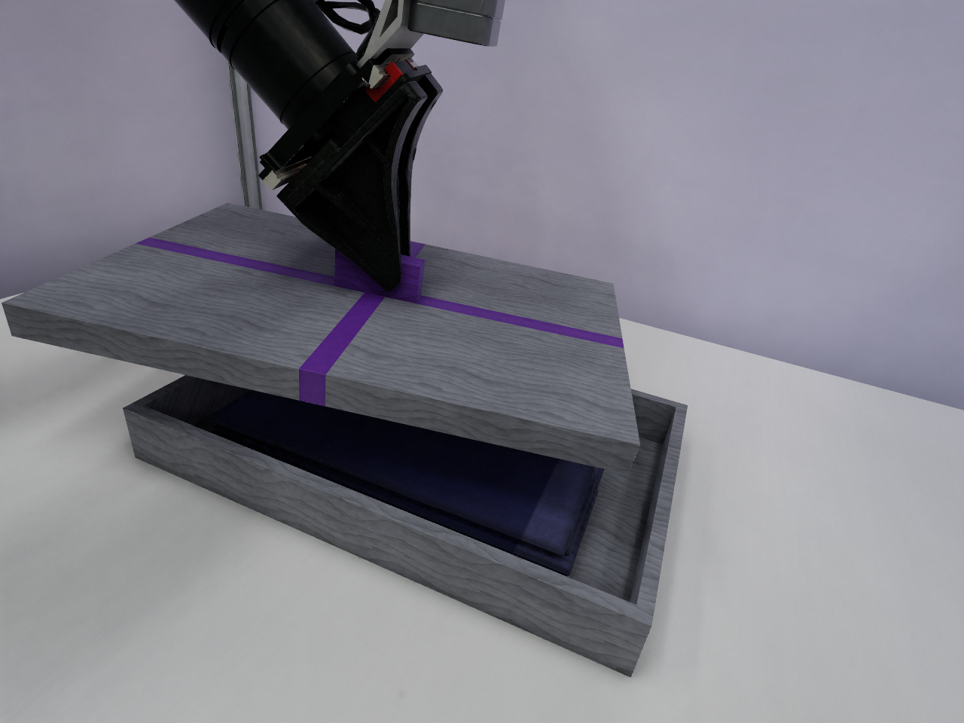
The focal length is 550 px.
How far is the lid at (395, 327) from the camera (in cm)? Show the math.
True size ~ 33.3 cm
Endpoints: (95, 261), (629, 380)
Size in pixels = sqrt((629 - 95)**2 + (380 - 261)**2) = 547 px
Distance = focal length * true size / size in pixels = 550 * 33.3 / 547 = 33.5 cm
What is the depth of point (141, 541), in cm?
30.2
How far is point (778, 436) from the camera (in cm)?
46.1
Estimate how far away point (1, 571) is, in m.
0.277
